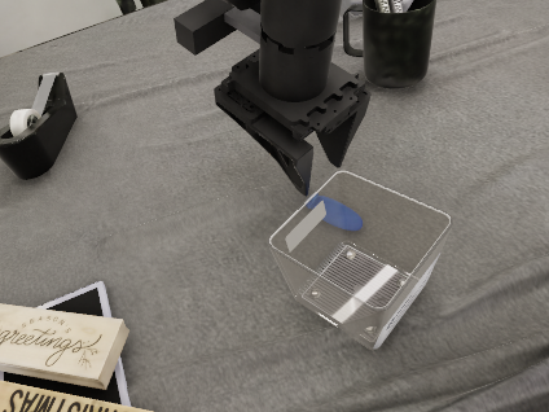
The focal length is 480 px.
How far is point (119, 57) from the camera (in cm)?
83.1
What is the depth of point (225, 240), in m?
0.482
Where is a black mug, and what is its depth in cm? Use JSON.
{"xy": [390, 49], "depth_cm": 56.8}
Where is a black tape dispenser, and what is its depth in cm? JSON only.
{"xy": [20, 157], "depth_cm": 58.4}
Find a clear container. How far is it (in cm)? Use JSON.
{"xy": [343, 297], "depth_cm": 32.7}
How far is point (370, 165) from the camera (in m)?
0.520
